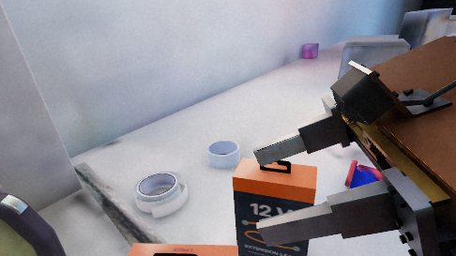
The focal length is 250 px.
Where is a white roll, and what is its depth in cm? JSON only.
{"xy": [144, 185], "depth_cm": 60.3}
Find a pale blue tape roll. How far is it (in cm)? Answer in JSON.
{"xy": [234, 158], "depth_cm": 67.6}
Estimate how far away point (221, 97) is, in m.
1.24
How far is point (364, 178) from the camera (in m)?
0.52
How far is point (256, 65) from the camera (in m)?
1.50
